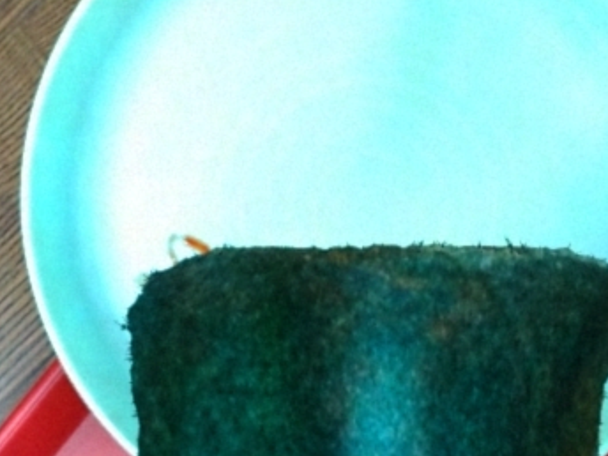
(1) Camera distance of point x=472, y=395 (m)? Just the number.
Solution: 0.097
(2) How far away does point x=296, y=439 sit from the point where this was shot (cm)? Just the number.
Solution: 9.5
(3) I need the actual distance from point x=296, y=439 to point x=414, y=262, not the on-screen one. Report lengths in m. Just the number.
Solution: 0.024
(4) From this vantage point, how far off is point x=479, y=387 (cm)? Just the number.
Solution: 9.7
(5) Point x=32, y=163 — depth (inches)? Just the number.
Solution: 9.0
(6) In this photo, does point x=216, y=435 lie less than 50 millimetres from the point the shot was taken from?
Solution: nope
